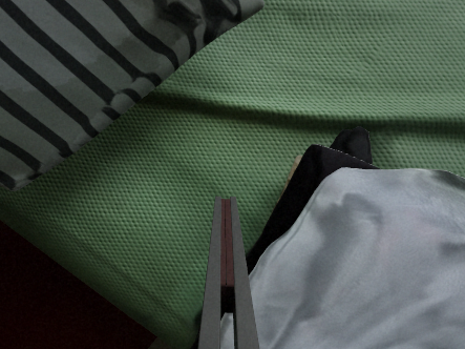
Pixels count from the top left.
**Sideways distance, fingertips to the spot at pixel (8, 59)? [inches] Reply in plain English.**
7.1 inches left, approximately.

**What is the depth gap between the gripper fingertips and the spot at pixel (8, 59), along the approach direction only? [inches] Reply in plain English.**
It's 4.0 inches.

